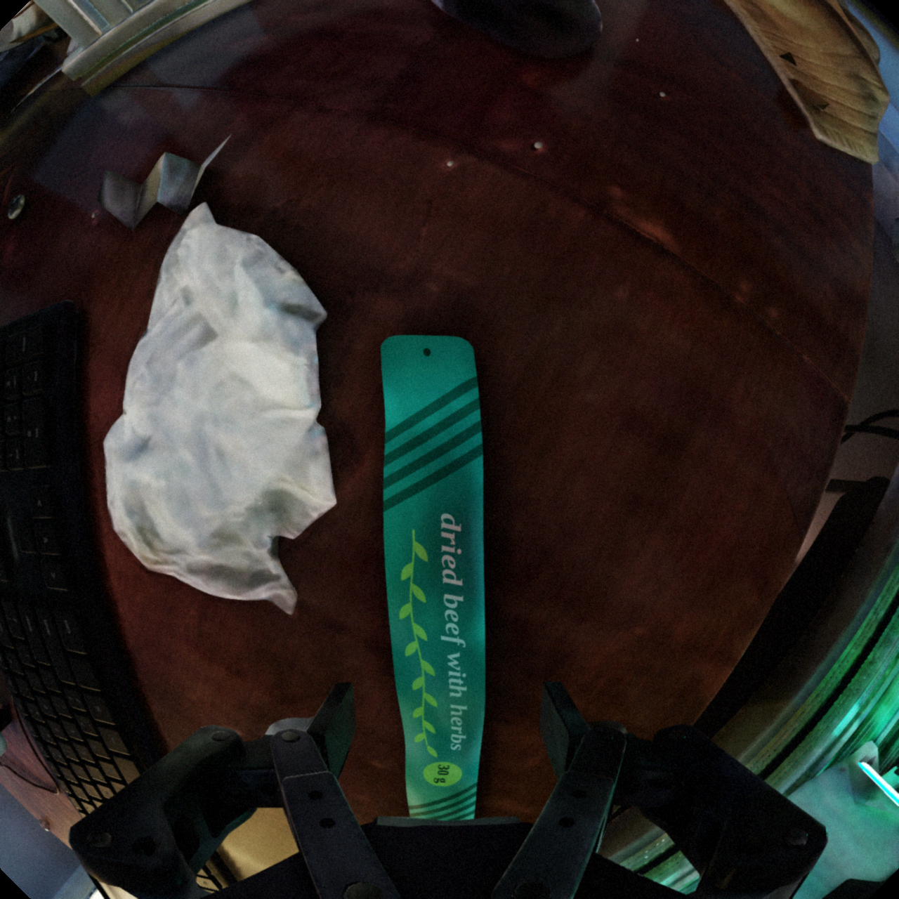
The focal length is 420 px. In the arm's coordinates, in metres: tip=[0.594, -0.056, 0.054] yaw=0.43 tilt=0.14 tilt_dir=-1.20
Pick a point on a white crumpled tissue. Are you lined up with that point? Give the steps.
White crumpled tissue: at (277, 487)
Where the gripper would land: (448, 685)
Gap right in the picture: about -0.065 m
Gap up in the picture: about 0.076 m
Picture right, in the arm's axes = (cos(yaw), sin(yaw)) = (cos(0.43), sin(0.43)) = (0.909, 0.417)
Picture up, in the arm's axes = (-sin(yaw), cos(yaw)) = (-0.417, 0.909)
Move = gap right * picture right + gap up * picture up = -0.065 * (0.909, 0.417) + 0.076 * (-0.417, 0.909) = (-0.091, 0.042) m
Goal = tip + move = (0.594, -0.056) + (-0.091, 0.042) = (0.503, -0.014) m
Distance to move = sqrt((-0.091)^2 + 0.042^2) = 0.100 m
Lined up (within 0.02 m)? 0.100 >= 0.02, so no
